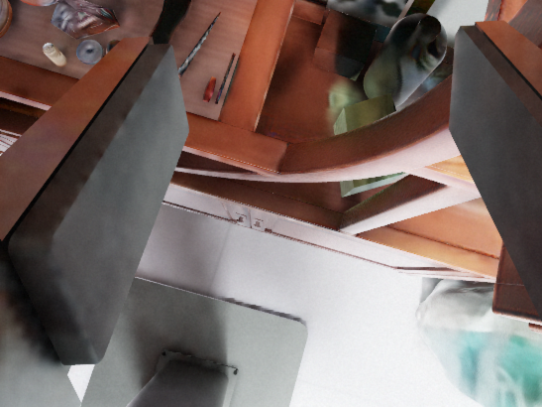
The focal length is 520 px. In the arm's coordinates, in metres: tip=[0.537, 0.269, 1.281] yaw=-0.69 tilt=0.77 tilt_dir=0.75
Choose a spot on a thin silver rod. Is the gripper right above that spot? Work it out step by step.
Thin silver rod: at (180, 74)
Going straight down, the gripper lands at: (258, 253)
Error right in the image ≈ -0.073 m
Error up in the image ≈ 0.146 m
Image right, in the arm's axes = (cos(yaw), sin(yaw)) = (cos(-0.69), sin(-0.69)) = (0.771, -0.637)
Image up, in the arm's axes = (-sin(yaw), cos(yaw)) = (0.637, 0.771)
Move = error right × image right + error up × image up = -0.073 × (0.771, -0.637) + 0.146 × (0.637, 0.771) = (0.037, 0.159) m
New position = tip + move = (0.537, 0.269) + (0.037, 0.159) = (0.574, 0.428) m
Distance to move = √(0.037² + 0.159²) = 0.163 m
Lined up (within 0.02 m)? 0.163 ≥ 0.02, so no
